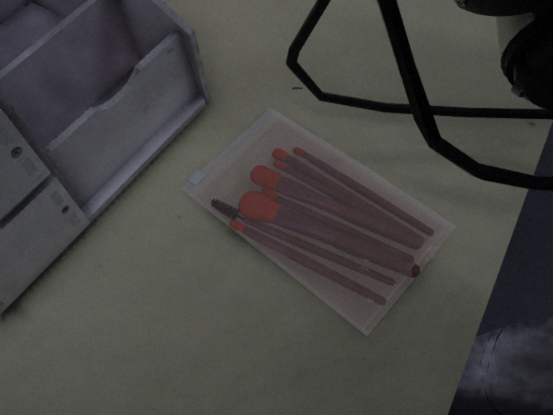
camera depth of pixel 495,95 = 37.3 cm.
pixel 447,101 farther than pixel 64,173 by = 6.2 cm.
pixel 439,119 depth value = 36.6 cm.
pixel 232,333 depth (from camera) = 30.3 cm.
